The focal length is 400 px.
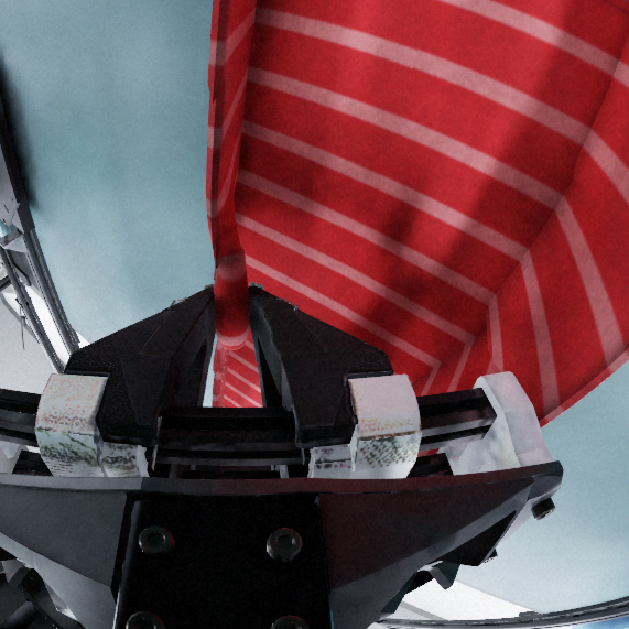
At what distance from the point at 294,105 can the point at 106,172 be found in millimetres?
175

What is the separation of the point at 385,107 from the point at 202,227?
142 millimetres

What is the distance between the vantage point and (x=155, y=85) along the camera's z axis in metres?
0.177

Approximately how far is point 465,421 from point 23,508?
0.093 metres

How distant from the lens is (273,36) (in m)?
0.130

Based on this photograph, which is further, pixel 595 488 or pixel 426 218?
pixel 595 488

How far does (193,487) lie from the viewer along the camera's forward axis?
0.056 metres

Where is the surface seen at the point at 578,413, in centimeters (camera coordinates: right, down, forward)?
(14.4, 5.8, 18.4)

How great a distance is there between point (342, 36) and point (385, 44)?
1.7cm

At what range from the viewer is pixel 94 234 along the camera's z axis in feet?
1.031

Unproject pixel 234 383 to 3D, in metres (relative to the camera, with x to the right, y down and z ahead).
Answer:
(-0.066, 0.060, 0.335)

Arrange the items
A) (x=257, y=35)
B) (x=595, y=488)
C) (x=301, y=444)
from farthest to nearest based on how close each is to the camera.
(x=595, y=488) > (x=257, y=35) > (x=301, y=444)

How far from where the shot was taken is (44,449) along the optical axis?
0.213ft

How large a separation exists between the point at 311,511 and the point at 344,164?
0.445 ft

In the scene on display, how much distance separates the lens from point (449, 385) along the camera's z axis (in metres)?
0.170

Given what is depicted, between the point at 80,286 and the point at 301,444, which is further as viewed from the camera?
the point at 80,286

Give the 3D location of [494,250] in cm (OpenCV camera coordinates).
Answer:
(7.3, -2.2, 15.0)

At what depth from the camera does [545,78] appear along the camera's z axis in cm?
9.9

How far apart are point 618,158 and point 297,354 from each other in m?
0.107

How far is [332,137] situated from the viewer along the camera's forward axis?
151mm

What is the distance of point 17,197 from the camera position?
11.83 inches

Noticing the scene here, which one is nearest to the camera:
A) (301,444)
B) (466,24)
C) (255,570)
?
(255,570)

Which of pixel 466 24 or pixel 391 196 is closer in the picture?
pixel 466 24
